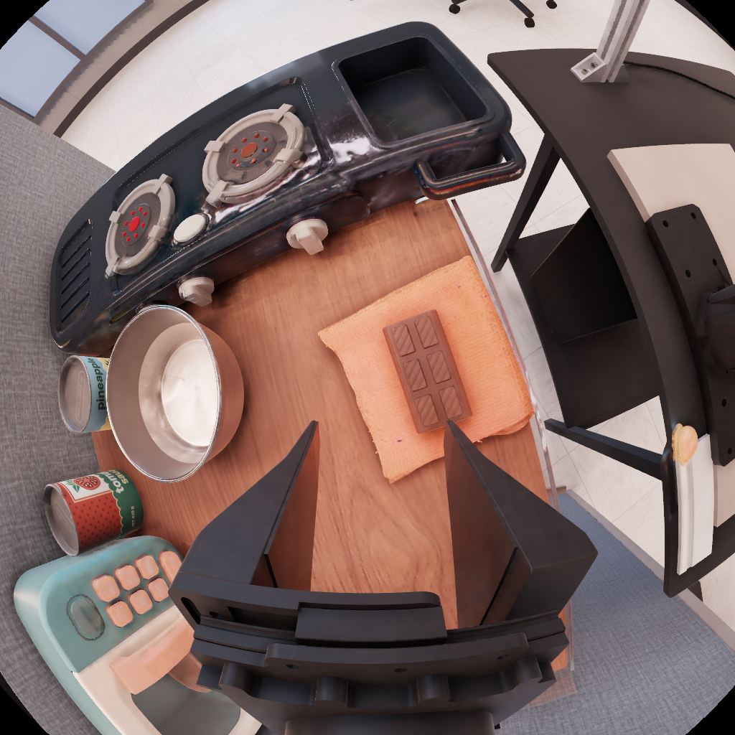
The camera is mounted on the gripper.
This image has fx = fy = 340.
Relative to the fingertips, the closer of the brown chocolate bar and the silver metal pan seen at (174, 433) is the brown chocolate bar.
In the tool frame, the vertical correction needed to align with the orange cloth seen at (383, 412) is 2.0 cm down.
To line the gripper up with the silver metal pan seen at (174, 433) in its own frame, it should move 16.3 cm to the left and 5.8 cm down.
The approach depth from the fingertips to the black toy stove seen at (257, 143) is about 10.3 cm.
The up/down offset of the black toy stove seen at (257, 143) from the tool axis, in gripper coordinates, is 15.5 cm up.
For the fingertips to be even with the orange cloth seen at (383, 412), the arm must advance 6.0 cm.
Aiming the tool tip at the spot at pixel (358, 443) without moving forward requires 1.2 cm to the left and 4.4 cm down.
